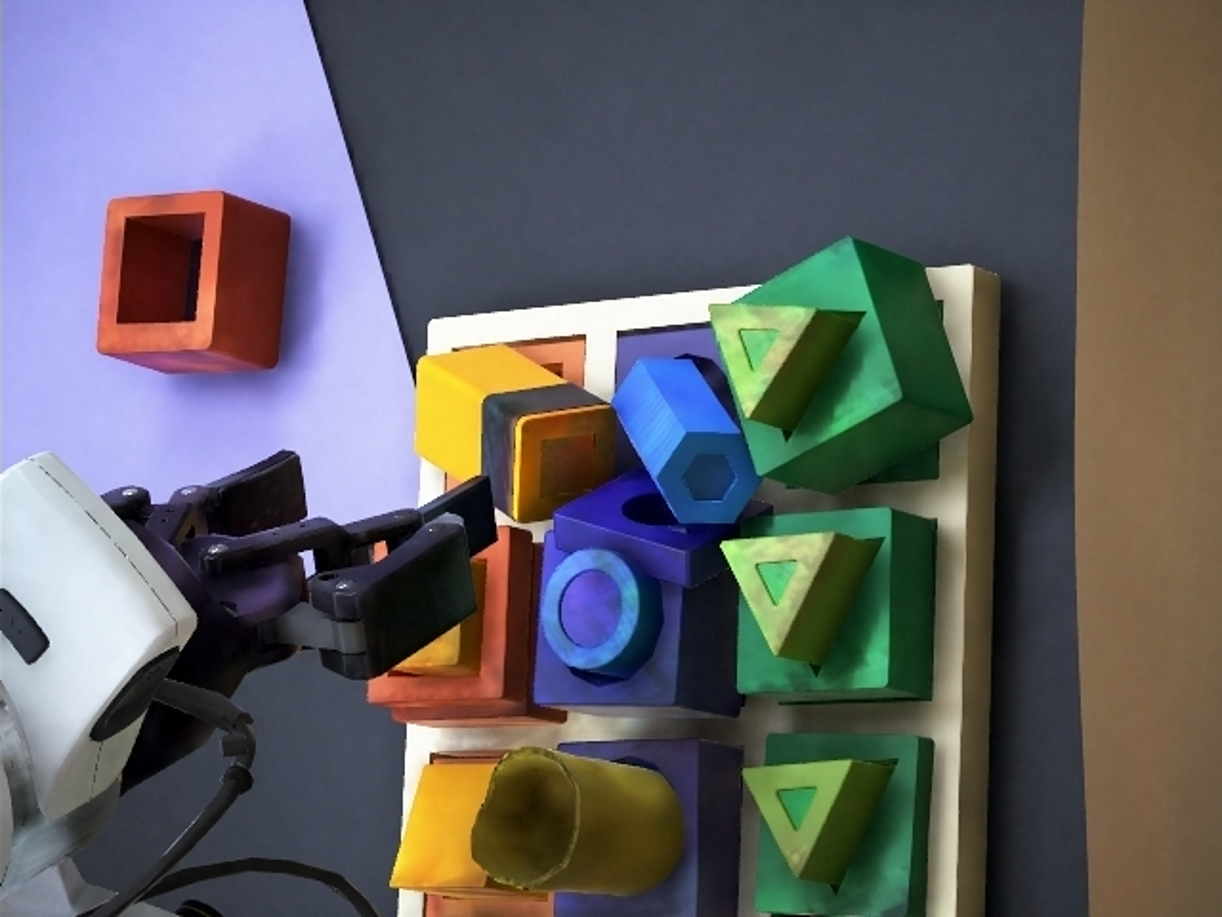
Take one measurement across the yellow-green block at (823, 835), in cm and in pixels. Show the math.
Actual size ≈ 3.8 cm
Edges: (817, 762), (828, 884)
Size in the image = √((828 - 817)² + (884 - 762)²) = 122 px
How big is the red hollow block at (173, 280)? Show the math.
Actual size ≈ 6.4 cm
Edges: (101, 275), (284, 289)
Size in the image = √((284 - 101)² + (289 - 275)²) = 184 px
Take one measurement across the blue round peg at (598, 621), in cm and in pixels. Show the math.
Actual size ≈ 3.7 cm
Edges: (582, 670), (621, 554)
Size in the image = √((621 - 582)² + (670 - 554)²) = 122 px
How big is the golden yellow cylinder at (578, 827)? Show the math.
Actual size ≈ 6.4 cm
Edges: (479, 808), (683, 847)
Size in the image = √((683 - 479)² + (847 - 808)²) = 208 px
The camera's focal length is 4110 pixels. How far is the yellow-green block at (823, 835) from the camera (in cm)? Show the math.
Depth = focal length × actual size / size in the image = 4110 × 3.8 / 122 = 128.0 cm
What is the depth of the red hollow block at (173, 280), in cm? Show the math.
Depth = focal length × actual size / size in the image = 4110 × 6.4 / 184 = 143.0 cm
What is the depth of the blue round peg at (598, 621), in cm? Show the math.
Depth = focal length × actual size / size in the image = 4110 × 3.7 / 122 = 124.6 cm
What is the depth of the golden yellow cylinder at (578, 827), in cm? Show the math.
Depth = focal length × actual size / size in the image = 4110 × 6.4 / 208 = 126.5 cm
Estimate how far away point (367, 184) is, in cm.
142.0
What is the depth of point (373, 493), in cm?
139.3
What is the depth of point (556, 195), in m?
1.371
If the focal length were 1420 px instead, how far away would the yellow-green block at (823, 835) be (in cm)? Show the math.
Depth = focal length × actual size / size in the image = 1420 × 3.8 / 122 = 44.2 cm
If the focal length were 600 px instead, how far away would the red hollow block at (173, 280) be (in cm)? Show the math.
Depth = focal length × actual size / size in the image = 600 × 6.4 / 184 = 20.9 cm
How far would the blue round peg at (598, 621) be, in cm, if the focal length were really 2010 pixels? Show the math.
Depth = focal length × actual size / size in the image = 2010 × 3.7 / 122 = 61.0 cm
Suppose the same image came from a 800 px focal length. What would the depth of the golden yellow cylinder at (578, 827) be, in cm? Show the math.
Depth = focal length × actual size / size in the image = 800 × 6.4 / 208 = 24.6 cm
